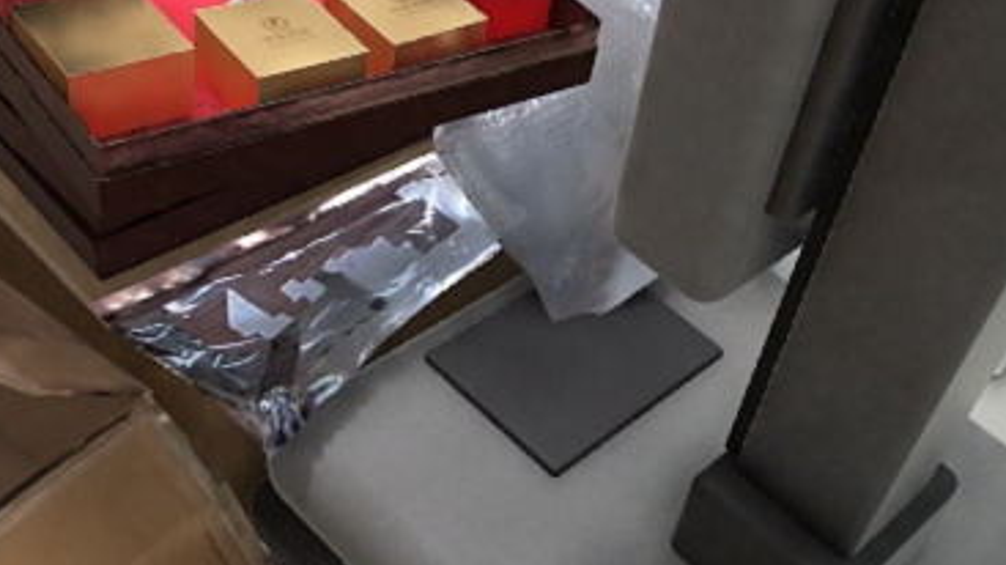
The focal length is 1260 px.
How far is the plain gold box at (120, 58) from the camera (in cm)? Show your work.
True span ~ 8.7 cm
Endpoints: (43, 73), (191, 45)
Span in pixels = sqrt((191 - 43)**2 + (73 - 45)**2) = 151 px
Distance = focal length * true span / span in pixels = 1260 * 8.7 / 151 = 72.6 cm
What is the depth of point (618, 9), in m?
1.111
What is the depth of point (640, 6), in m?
1.107
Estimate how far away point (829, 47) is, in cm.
62.4
